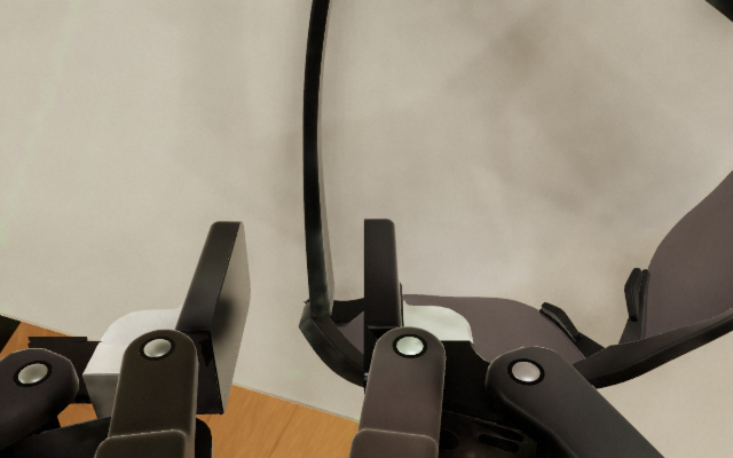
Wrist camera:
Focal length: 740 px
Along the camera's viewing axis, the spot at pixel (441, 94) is 18.3 cm out.
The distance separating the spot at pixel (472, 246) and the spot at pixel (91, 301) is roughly 11.8 cm.
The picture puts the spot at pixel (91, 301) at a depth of 22.9 cm.
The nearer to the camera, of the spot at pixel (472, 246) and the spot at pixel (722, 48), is the spot at pixel (722, 48).
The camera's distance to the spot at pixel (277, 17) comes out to 17.4 cm.
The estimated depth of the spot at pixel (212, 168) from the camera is 19.9 cm.
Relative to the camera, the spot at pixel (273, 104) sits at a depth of 18.7 cm.
